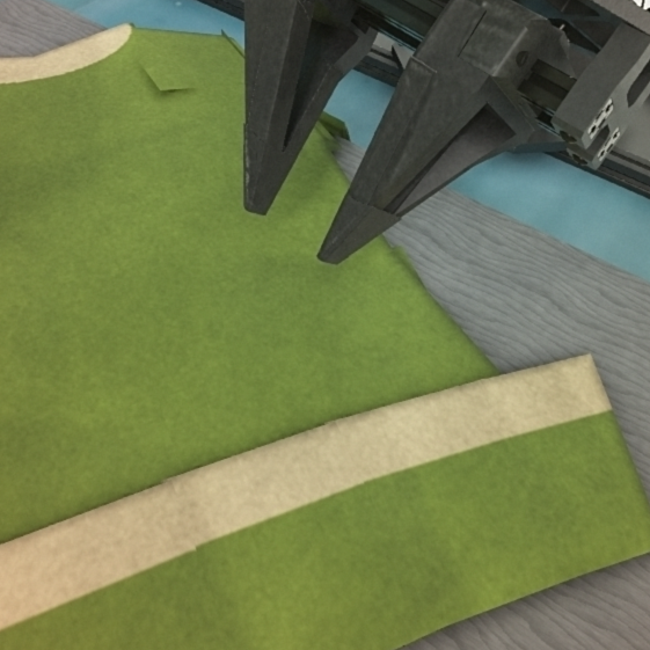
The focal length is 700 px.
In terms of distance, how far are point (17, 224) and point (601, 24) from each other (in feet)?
0.843

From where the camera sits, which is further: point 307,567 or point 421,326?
point 421,326

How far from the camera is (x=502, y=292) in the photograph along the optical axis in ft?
1.077

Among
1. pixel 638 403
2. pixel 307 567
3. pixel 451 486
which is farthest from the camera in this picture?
pixel 638 403

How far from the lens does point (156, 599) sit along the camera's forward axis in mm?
223

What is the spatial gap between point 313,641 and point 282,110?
0.177m

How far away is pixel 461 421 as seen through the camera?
272 mm

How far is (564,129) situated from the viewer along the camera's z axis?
19.5 centimetres

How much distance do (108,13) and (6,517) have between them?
555mm

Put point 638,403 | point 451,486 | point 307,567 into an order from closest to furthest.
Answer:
point 307,567 → point 451,486 → point 638,403

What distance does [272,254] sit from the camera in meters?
0.326

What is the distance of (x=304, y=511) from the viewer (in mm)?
245

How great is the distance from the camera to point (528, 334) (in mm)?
314

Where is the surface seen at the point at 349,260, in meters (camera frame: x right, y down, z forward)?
(0.011, -0.030, 0.328)

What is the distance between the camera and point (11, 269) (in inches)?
12.18

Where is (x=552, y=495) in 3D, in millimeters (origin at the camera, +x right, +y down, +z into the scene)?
(83, 62, 255)

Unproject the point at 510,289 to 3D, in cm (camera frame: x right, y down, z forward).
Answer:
(8.7, -1.7, 33.0)

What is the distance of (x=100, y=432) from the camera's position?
0.263 metres

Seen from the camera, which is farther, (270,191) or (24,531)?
(270,191)

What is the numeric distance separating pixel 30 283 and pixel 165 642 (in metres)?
0.167

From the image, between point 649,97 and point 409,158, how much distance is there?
1.720 feet

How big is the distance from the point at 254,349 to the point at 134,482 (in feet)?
0.239

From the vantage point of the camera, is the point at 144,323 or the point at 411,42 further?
the point at 144,323
